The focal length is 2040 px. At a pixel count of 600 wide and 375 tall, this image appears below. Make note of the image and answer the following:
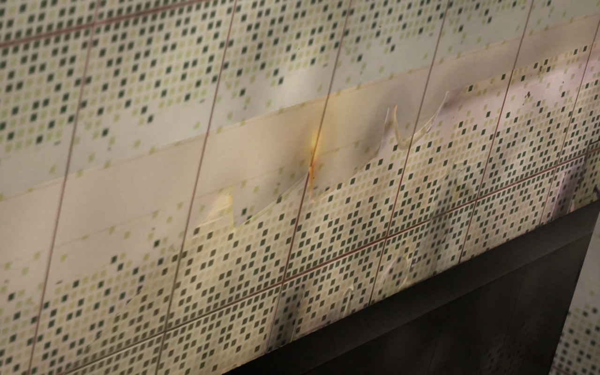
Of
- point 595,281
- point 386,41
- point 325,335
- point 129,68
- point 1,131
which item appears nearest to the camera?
point 1,131

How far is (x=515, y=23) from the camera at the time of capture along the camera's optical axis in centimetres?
373.2

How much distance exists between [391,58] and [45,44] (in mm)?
904

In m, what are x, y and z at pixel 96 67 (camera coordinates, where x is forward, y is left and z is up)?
(2.755, 0.275, 0.161)

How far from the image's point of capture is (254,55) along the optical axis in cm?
306.1

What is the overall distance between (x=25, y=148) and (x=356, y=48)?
2.527 ft

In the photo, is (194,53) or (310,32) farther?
(310,32)

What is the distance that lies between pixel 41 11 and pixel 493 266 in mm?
1715

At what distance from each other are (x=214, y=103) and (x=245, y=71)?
74 millimetres

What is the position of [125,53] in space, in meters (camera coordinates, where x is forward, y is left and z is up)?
(2.795, 0.238, 0.184)

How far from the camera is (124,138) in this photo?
9.448 ft

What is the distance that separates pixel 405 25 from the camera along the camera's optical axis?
3400 mm

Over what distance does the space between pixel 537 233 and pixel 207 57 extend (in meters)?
1.44

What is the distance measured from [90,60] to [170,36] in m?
0.17

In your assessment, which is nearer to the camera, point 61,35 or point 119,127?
point 61,35

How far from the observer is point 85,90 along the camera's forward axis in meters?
2.76

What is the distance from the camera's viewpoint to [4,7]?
254.7cm

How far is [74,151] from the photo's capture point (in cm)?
279.4

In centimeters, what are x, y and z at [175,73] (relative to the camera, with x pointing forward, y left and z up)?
(291.3, 17.7, 16.3)

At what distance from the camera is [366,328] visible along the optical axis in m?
3.76

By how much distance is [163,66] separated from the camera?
2.88 metres

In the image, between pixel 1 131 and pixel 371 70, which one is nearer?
pixel 1 131

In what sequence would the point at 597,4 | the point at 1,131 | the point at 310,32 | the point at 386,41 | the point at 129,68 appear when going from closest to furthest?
the point at 1,131 < the point at 129,68 < the point at 310,32 < the point at 386,41 < the point at 597,4
